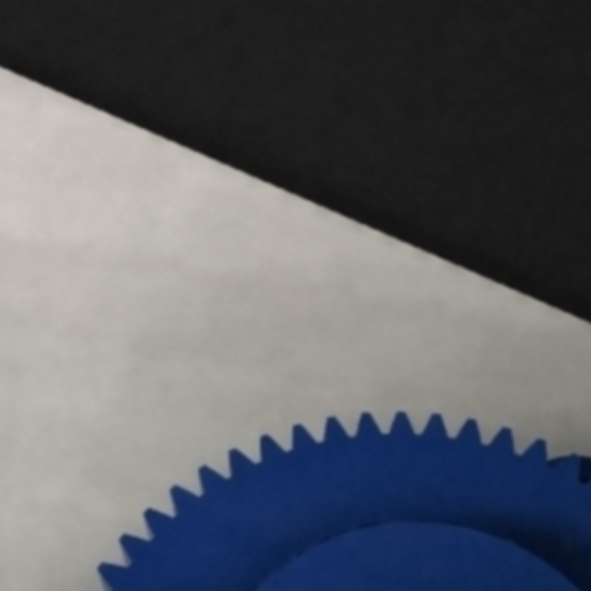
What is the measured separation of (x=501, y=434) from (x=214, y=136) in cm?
10.1

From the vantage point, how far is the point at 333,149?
21.1 centimetres

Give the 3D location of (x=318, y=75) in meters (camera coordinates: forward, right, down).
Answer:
(0.219, 0.004, -0.036)

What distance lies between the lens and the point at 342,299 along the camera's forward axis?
0.618ft

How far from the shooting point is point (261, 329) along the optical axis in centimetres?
18.5

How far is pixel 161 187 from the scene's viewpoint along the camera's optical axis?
19.8 centimetres

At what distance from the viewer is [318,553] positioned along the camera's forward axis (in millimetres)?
107

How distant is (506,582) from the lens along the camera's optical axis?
0.348 ft

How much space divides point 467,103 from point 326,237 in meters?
0.04

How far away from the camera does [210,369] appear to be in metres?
0.18

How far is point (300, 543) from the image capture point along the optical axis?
0.12 m

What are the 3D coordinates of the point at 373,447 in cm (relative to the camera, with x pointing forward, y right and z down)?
(12.4, 0.7, 1.4)

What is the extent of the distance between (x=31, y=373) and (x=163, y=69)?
0.06 m

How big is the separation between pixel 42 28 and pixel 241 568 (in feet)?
0.43

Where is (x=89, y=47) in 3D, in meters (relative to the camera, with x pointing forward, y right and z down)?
(0.222, -0.034, -0.042)

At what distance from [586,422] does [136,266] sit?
6.6cm

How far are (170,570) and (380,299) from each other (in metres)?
0.08

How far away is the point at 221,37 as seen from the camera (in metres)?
0.22
